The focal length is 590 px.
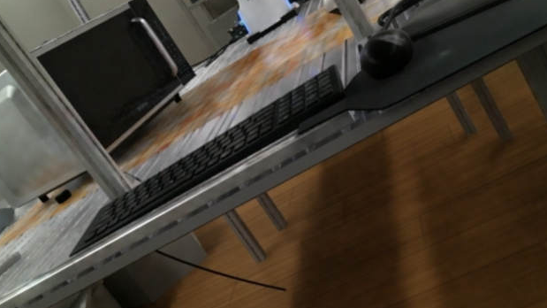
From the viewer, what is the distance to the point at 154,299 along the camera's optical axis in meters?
2.510

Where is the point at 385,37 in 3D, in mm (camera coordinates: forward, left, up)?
(615, -117, 121)

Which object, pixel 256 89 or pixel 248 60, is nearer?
pixel 256 89

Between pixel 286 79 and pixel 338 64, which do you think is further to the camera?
pixel 286 79

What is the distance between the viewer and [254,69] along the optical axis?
4.062ft

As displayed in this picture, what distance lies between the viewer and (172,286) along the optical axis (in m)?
2.541

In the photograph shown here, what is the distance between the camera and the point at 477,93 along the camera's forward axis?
1.901 meters

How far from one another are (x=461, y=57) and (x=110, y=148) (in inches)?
32.11

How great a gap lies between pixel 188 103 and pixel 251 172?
83.5 centimetres

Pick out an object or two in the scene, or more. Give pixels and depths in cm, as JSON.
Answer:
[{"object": "black computer mouse", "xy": [391, 42], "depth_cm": 60.2}]

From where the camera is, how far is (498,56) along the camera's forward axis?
0.522 meters

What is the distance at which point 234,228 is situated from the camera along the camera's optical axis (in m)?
2.196

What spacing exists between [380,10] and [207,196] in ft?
1.741

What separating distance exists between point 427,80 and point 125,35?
96.3 cm

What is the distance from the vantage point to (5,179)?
125.1 cm

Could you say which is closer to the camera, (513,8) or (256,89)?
(513,8)

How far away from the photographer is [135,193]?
74.8 centimetres

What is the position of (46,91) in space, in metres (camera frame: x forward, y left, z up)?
(0.783, 0.303, 0.083)
